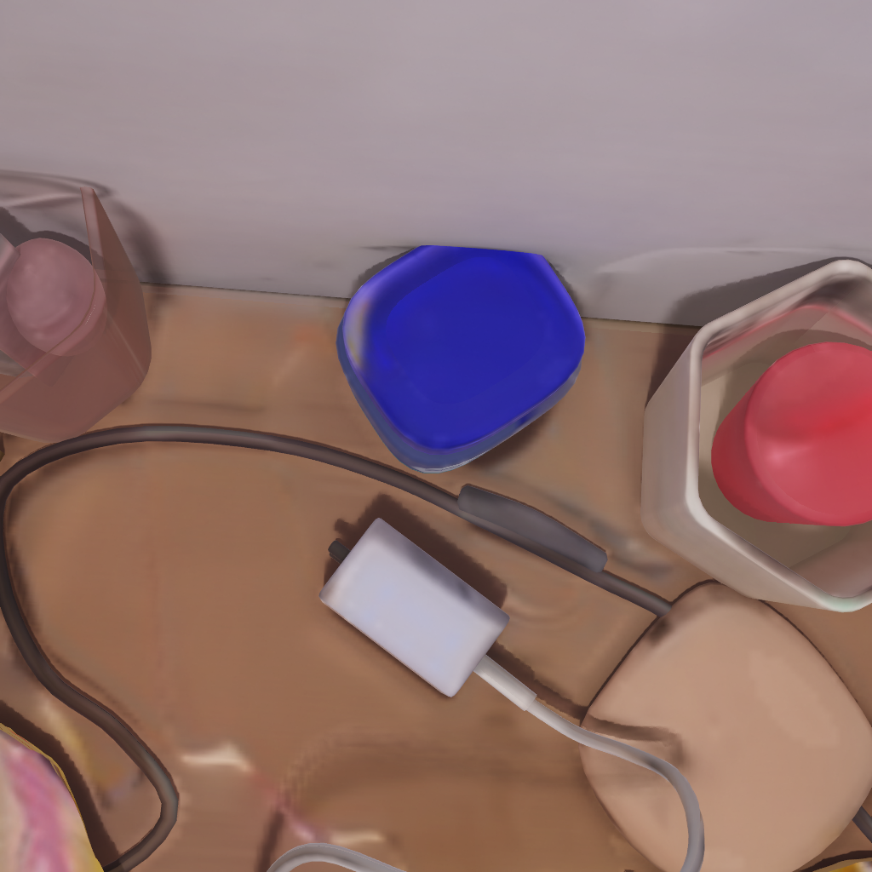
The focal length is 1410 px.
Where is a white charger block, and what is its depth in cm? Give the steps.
Location: (415, 586)
Opposite edges: (330, 544), (481, 659)
Span in pixels = sqrt((481 - 330)**2 + (659 - 544)**2) = 190 px
Physical span ~ 5.3 cm
Distance from the camera = focal length * physical span / span in pixels = 1410 * 5.3 / 190 = 39.3 cm
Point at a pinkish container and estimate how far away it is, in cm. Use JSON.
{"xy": [106, 351], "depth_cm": 36.5}
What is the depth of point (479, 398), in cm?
36.7
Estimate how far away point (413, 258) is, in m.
0.372
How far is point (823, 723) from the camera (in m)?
0.417
